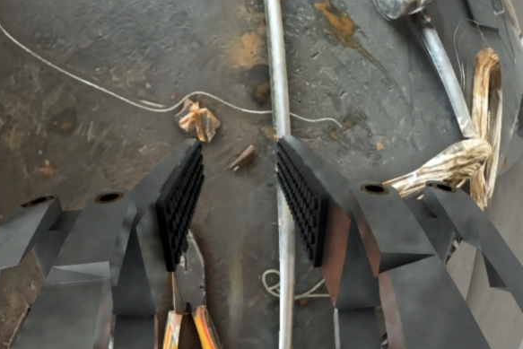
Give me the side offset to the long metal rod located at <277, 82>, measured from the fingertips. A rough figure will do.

Right: 3 cm

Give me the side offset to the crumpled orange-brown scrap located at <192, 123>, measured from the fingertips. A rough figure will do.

Left: 4 cm

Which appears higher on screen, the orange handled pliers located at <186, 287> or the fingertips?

The fingertips

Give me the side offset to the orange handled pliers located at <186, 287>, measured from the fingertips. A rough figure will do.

Left: 4 cm

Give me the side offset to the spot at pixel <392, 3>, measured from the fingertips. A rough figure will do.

Right: 18 cm

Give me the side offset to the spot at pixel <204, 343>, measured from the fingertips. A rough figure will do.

Left: 3 cm

